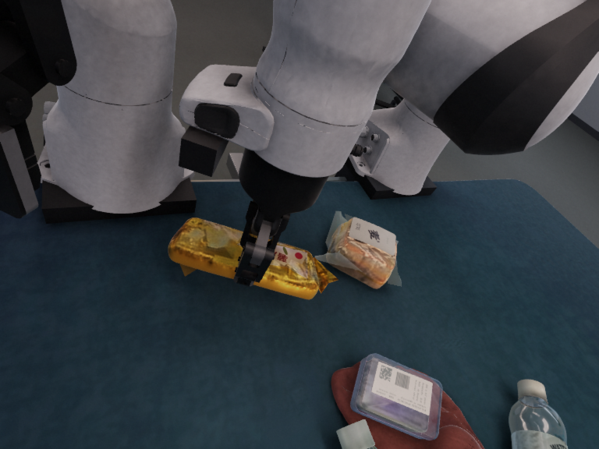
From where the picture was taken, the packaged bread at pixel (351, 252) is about 47.2 centimeters away.
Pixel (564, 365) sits 52.2 centimeters from the camera.
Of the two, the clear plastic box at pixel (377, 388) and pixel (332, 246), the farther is pixel (332, 246).
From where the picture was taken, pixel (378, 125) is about 63.7 centimeters away.
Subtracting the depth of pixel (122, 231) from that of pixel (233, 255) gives -5.7 centimeters.
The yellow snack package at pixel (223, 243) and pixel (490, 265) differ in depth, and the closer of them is the yellow snack package at pixel (223, 243).
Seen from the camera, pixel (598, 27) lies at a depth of 17.9 centimeters.
